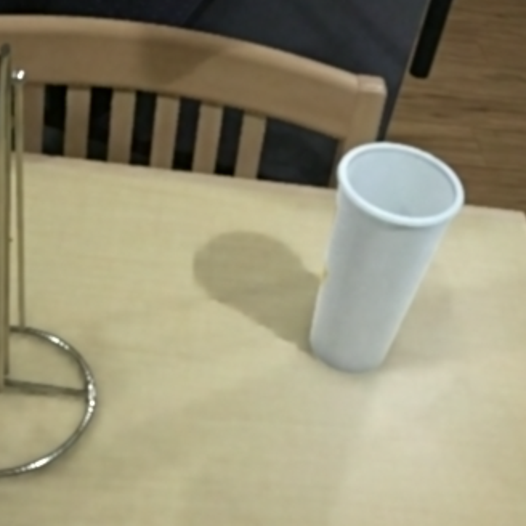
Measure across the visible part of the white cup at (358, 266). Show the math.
Real size ≈ 18.4 cm
Edge pixels: (315, 352), (418, 150)
Size in the image = √((418 - 315)² + (352 - 150)²) = 227 px
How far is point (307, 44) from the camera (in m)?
1.198
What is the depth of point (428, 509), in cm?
63.2
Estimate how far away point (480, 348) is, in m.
0.764
